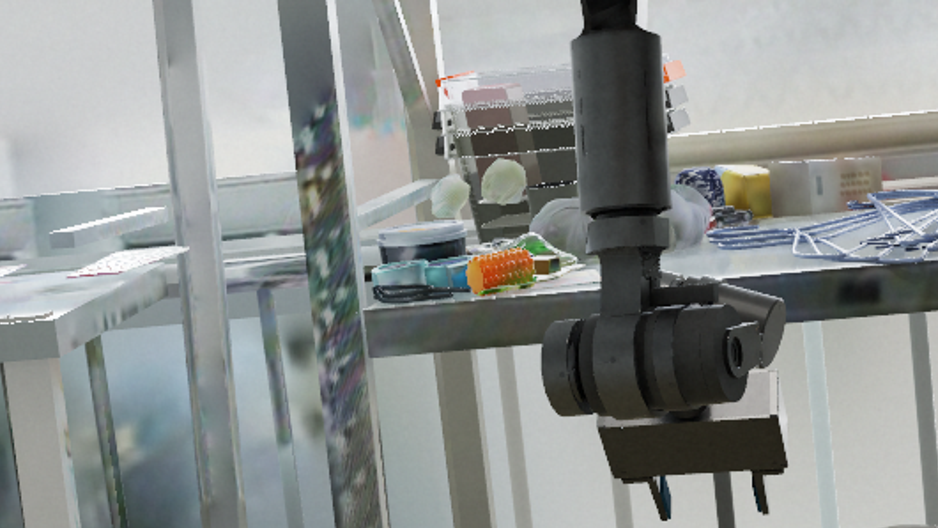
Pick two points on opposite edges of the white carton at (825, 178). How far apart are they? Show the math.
Real size ~ 6.1 cm
Edges: (824, 159), (827, 212)
Apparent size = sqrt((827 - 824)**2 + (212 - 159)**2) = 53 px
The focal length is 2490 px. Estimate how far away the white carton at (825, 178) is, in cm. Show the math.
Distance = focal length * real size / apparent size = 2490 * 6.1 / 53 = 286.6 cm
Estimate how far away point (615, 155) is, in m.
1.572
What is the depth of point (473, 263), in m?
2.451
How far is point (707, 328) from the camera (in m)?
1.546
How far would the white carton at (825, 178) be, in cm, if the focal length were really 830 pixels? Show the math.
Distance = focal length * real size / apparent size = 830 * 6.1 / 53 = 95.5 cm
